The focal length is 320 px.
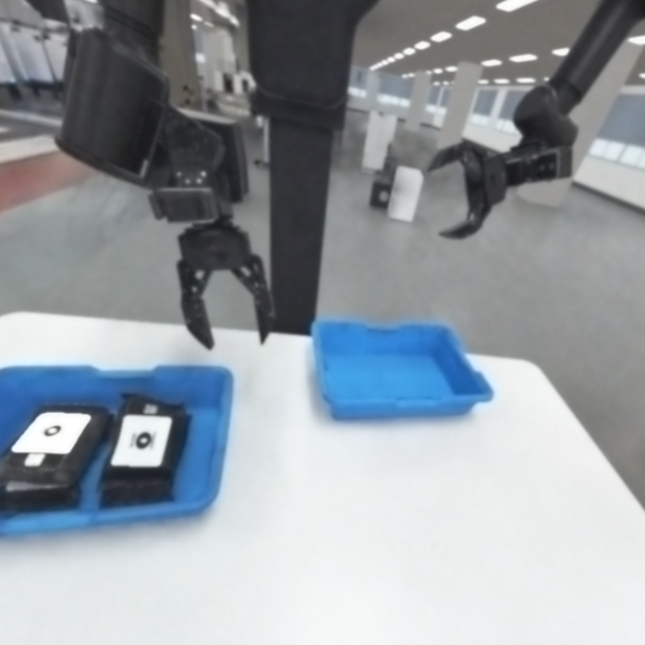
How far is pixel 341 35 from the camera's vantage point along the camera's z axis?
2.008ft

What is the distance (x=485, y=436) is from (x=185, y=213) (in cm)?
57.9

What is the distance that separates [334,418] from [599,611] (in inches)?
17.45

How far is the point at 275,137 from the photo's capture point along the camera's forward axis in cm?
83.6

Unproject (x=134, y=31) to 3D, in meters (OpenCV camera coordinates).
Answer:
(-0.276, -0.426, 0.608)

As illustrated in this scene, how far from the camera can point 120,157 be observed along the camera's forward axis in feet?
1.357

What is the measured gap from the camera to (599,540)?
39.2 cm

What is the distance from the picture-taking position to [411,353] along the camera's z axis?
733 mm

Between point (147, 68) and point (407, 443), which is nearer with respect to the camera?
point (147, 68)

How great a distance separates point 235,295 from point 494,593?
7.431 feet

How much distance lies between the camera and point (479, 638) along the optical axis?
11.64 inches

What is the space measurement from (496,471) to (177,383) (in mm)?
552

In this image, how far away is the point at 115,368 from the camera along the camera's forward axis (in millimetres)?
628

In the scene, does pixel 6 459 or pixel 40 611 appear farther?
pixel 6 459

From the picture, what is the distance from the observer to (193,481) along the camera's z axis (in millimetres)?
443

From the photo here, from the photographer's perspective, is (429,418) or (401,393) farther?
(401,393)

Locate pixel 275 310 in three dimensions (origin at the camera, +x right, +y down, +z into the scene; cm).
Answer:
(-13.6, -1.5, 108.0)
